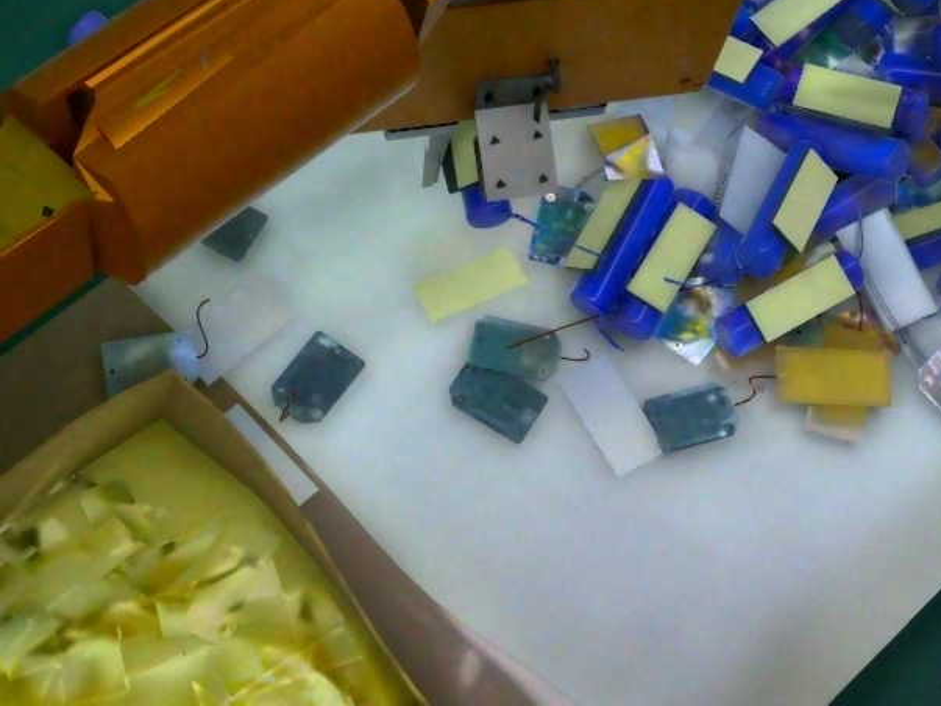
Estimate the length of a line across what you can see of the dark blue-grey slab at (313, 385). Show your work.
Real size ≈ 2.4 cm
Edge pixels: (288, 365), (335, 402)
Apparent size = √((335 - 288)² + (402 - 365)²) = 60 px
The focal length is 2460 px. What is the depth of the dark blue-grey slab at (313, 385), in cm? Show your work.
Distance from the camera = focal length × real size / apparent size = 2460 × 2.4 / 60 = 98.4 cm
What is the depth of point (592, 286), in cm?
100.2
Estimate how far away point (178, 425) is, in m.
0.933
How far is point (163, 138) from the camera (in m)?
0.601
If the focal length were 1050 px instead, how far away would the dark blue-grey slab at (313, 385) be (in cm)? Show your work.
Distance from the camera = focal length × real size / apparent size = 1050 × 2.4 / 60 = 42.0 cm
